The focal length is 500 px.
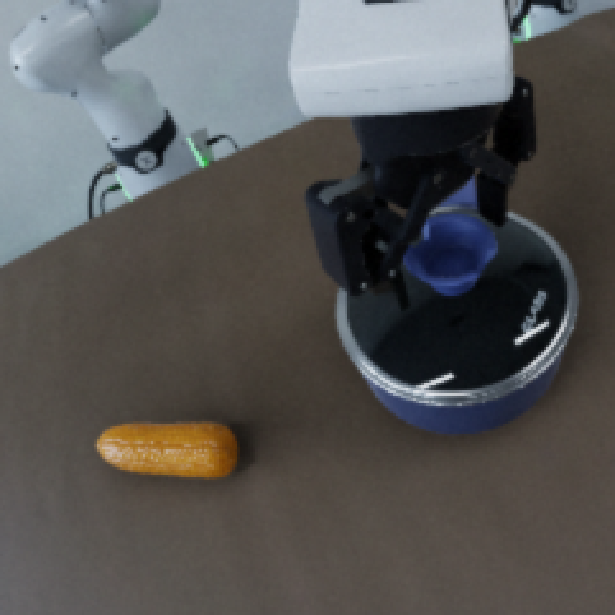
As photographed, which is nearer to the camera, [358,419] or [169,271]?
[358,419]

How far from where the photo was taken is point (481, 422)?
32.5 centimetres

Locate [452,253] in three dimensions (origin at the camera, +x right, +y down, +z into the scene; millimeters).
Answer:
(97, -35, 321)

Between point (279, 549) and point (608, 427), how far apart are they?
26.2cm

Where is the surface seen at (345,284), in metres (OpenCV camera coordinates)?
(0.019, -0.011, 0.246)

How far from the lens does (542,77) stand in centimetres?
57.8

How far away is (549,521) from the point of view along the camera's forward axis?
301 millimetres

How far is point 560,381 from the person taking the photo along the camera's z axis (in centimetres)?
35.5

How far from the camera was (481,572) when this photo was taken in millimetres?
299

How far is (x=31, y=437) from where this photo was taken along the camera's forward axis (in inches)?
19.06

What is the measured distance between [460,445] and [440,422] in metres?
0.04

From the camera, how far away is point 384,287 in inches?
10.69

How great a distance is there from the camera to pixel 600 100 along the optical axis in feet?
1.70

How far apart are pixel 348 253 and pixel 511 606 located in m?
0.26

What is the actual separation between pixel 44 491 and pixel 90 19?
0.58m

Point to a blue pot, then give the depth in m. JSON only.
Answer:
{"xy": [526, 399], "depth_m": 0.317}

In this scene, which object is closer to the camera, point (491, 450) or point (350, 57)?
point (350, 57)

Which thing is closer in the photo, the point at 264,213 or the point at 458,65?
the point at 458,65
